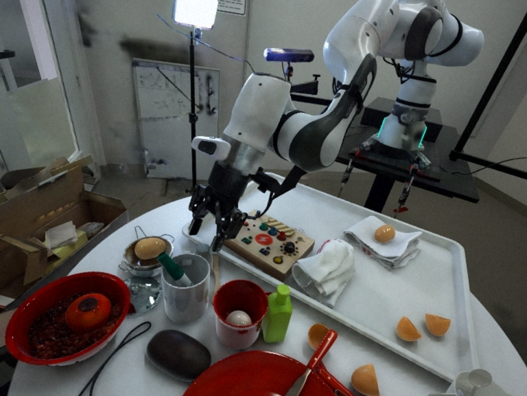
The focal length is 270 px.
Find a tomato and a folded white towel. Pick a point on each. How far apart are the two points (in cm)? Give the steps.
Tomato: pixel (94, 311), depth ≈ 43.3 cm
Folded white towel: pixel (361, 230), depth ≈ 74.9 cm
Offset across the image ≈ 54.7 cm
Depth offset = 74.9 - 43.3 = 31.6 cm
Straight-line distance = √(offset across the image² + depth offset²) = √(54.7² + 31.6²) = 63.2 cm
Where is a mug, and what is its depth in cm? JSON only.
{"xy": [241, 300], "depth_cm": 51.6}
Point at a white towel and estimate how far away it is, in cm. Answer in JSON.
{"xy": [333, 267], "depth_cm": 57.2}
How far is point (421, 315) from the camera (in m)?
0.574
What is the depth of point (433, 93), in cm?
90.6
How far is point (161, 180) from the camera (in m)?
2.324
